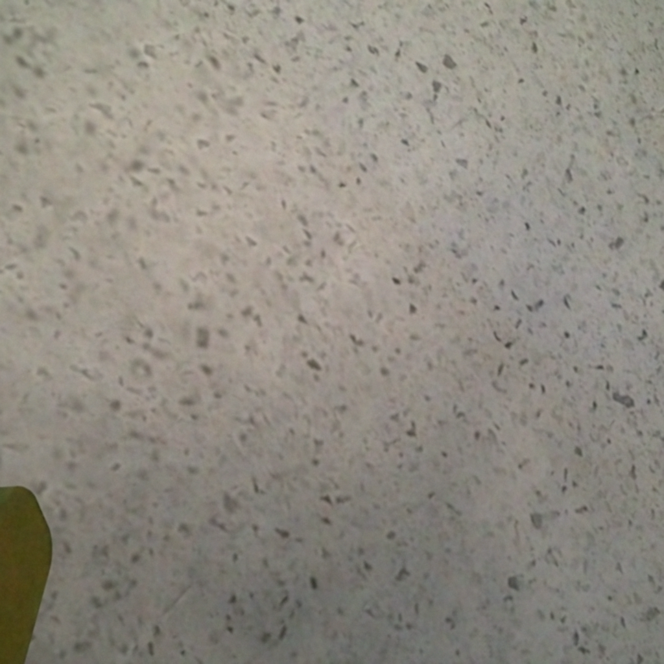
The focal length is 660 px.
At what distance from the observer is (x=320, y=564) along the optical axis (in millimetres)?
159

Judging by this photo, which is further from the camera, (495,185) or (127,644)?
(495,185)

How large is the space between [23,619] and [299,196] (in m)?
0.11

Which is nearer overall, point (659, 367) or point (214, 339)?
point (214, 339)

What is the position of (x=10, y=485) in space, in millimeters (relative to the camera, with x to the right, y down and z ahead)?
(-70, 33, 143)

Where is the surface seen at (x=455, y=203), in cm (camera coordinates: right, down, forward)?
(3.4, -3.6, 18.2)

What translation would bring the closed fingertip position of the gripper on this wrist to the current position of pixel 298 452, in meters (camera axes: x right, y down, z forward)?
(-0.013, 0.006, 0.067)

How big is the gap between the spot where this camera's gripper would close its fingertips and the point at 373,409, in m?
0.07

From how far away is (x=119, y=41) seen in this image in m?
0.16

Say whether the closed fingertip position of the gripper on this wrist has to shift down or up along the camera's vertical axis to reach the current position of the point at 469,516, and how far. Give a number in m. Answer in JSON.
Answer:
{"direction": "down", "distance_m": 0.024}

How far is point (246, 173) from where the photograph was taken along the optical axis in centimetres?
16.6

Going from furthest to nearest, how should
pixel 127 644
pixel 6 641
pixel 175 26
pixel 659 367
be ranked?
pixel 659 367, pixel 175 26, pixel 127 644, pixel 6 641

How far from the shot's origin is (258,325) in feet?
0.53

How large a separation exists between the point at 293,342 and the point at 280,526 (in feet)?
0.15

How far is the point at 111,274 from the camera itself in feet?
0.51

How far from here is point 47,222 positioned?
0.498 ft

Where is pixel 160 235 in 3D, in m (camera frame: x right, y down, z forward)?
(-0.041, -0.023, 0.158)

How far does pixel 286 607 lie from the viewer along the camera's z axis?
15.6 centimetres

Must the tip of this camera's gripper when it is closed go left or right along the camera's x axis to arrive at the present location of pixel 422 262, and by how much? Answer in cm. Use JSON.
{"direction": "right", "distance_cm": 1.9}

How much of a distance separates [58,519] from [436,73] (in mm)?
151

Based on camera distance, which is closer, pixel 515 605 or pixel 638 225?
pixel 515 605

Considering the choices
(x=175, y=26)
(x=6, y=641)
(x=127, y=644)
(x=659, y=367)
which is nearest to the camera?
(x=6, y=641)

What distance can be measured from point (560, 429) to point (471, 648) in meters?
0.06

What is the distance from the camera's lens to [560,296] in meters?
0.19

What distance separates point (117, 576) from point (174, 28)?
13.3 centimetres

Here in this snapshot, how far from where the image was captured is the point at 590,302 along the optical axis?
19.0 centimetres

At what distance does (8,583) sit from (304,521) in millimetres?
83
